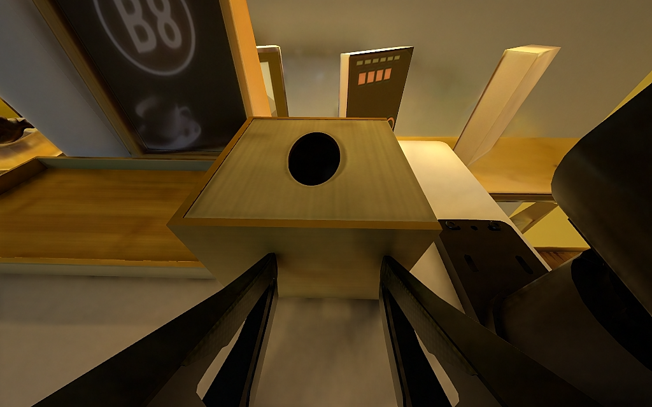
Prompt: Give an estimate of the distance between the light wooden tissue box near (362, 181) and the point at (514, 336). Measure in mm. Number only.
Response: 114

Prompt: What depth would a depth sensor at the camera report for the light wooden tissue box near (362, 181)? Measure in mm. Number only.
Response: 105

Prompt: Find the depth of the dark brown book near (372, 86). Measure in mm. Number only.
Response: 360

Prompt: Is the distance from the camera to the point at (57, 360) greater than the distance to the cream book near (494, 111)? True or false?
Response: False.

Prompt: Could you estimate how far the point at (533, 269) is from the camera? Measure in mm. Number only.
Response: 149

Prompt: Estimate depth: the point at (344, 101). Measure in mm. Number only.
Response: 356

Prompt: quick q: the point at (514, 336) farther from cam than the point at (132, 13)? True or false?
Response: False.

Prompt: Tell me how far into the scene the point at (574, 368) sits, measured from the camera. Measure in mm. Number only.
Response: 80

